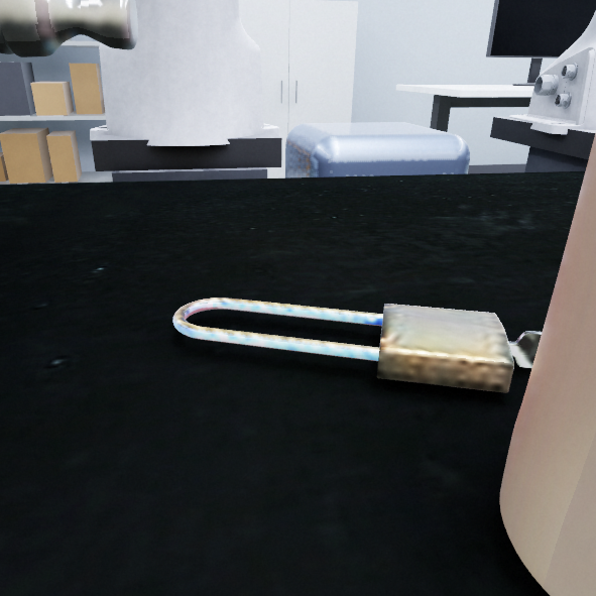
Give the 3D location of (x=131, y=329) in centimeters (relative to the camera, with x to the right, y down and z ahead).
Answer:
(-5.9, 1.1, 18.5)

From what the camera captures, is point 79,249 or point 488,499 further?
point 79,249

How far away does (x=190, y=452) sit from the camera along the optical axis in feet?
0.410

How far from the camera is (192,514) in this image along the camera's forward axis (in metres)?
0.107

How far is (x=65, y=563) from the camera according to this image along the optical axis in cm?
9.5

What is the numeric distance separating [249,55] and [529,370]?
434 mm

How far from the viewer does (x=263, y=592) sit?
0.298 ft

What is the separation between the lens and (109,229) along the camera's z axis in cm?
29.9

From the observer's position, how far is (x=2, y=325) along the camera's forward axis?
18.5 cm

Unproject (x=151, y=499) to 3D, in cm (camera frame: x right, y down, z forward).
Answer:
(-3.1, 4.3, 11.0)

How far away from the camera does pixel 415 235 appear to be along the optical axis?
29.8cm

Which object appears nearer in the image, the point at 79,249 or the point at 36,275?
the point at 36,275

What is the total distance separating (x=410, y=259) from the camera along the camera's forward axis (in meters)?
0.259

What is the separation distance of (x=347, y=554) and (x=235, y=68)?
1.548 ft

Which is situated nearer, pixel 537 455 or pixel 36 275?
pixel 537 455

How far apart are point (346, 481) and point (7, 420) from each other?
8.9cm

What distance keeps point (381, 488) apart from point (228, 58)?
1.486ft
